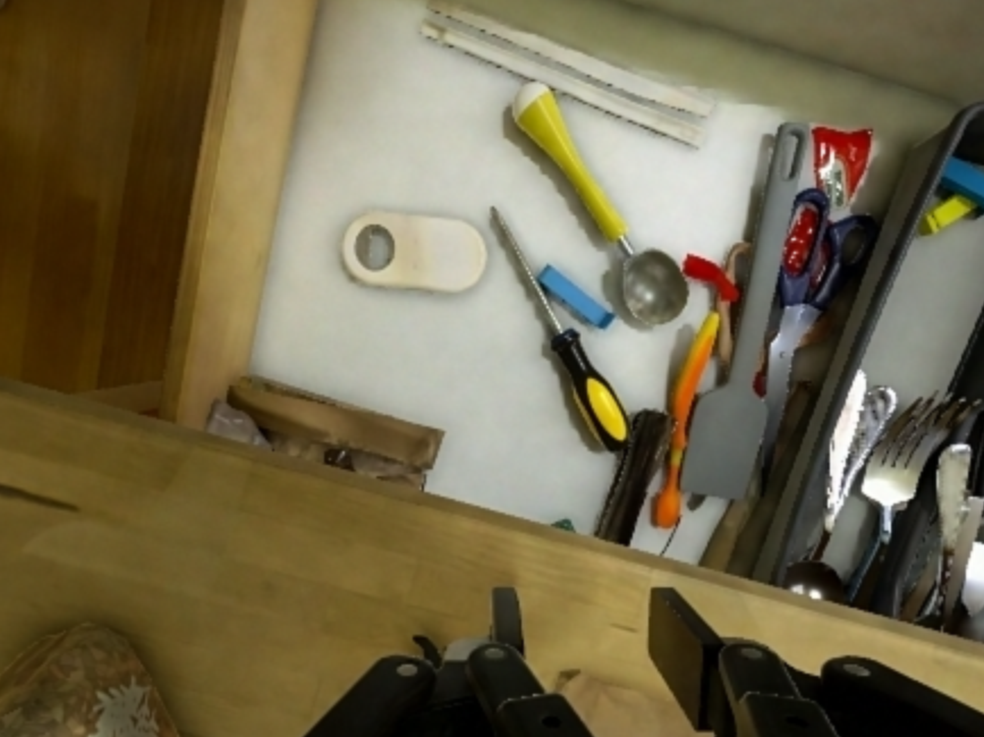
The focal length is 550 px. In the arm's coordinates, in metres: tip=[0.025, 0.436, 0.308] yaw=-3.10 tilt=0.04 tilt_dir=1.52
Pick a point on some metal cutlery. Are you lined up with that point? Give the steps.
Metal cutlery: at (948, 486)
Spot straight below the gripper: (514, 447)
Error right in the image ≈ 0.313 m
Error up in the image ≈ -0.024 m
Image right, in the arm's axes = (cos(yaw), sin(yaw)) = (cos(-3.10), sin(-3.10)) = (-0.999, -0.042)
Image up, in the arm's axes = (-sin(yaw), cos(yaw)) = (0.042, -0.999)
Move = error right × image right + error up × image up = 0.313 × (-0.999, -0.042) + (-0.024) × (0.042, -0.999) = (-0.314, 0.011) m
Goal = tip + move = (0.025, 0.436) + (-0.314, 0.011) = (-0.289, 0.447) m
Distance to move = √((-0.314)² + 0.011²) = 0.314 m
Lined up (within 0.02 m)? 0.314 ≥ 0.02, so no
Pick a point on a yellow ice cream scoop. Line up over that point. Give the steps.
Yellow ice cream scoop: at (536, 112)
Spot straight below the gripper: (514, 447)
Error right in the image ≈ 0.009 m
Error up in the image ≈ 0.226 m
Image right, in the arm's axes = (cos(yaw), sin(yaw)) = (cos(-3.10), sin(-3.10)) = (-0.999, -0.042)
Image up, in the arm's axes = (-sin(yaw), cos(yaw)) = (0.042, -0.999)
Move = error right × image right + error up × image up = 0.009 × (-0.999, -0.042) + 0.226 × (0.042, -0.999) = (0.001, -0.226) m
Goal = tip + move = (0.025, 0.436) + (0.001, -0.226) = (0.026, 0.210) m
Distance to move = √(0.001² + (-0.226)²) = 0.226 m
Already lined up (within 0.02 m)? 0.226 ≥ 0.02, so no
